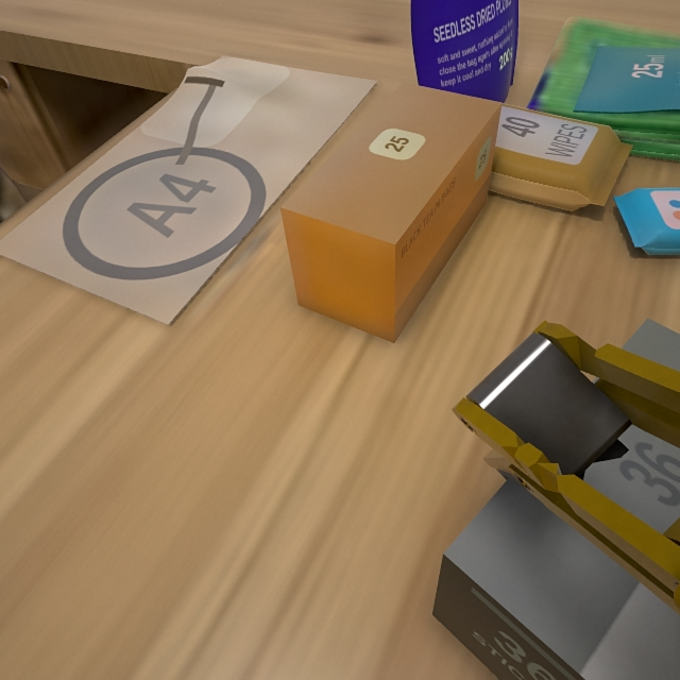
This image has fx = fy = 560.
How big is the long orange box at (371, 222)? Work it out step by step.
Real span ≈ 16.8 cm
Opposite edges: (314, 311), (456, 93)
Apparent span = √((456 − 314)² + (311 − 93)²) = 260 px
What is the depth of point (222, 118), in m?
0.52
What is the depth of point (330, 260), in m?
0.31
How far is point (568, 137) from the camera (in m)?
0.41
